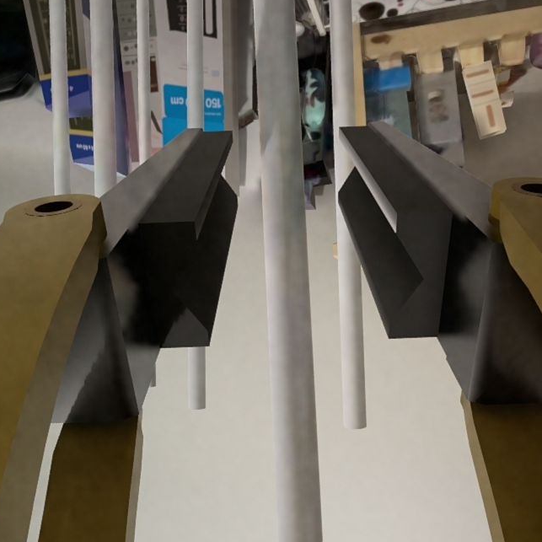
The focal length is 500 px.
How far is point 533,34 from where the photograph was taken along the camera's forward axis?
106.5 centimetres

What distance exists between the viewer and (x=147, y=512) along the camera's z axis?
1.552 m

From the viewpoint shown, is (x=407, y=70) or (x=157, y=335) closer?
(x=157, y=335)

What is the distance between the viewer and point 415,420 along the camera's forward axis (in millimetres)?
1360

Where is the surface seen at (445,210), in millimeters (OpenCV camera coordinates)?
(24, -8, 67)

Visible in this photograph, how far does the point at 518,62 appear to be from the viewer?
109.1 centimetres

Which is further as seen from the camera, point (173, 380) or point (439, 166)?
point (173, 380)

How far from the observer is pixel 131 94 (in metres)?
1.434

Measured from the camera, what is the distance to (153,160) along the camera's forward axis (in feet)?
0.315

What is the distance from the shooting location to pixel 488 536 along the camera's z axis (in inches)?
50.71

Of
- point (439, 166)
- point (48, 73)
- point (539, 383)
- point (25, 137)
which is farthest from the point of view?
point (25, 137)

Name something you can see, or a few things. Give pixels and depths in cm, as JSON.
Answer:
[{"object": "pole", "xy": [276, 28], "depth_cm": 13.6}]

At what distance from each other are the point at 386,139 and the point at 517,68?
138.0 centimetres

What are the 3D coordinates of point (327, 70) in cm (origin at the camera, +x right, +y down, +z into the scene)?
(16.8, -59.4, 147.4)

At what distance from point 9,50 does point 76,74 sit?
0.857 feet

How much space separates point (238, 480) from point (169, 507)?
0.243 meters

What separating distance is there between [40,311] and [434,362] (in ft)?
4.680

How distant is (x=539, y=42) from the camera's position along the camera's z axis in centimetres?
107.1
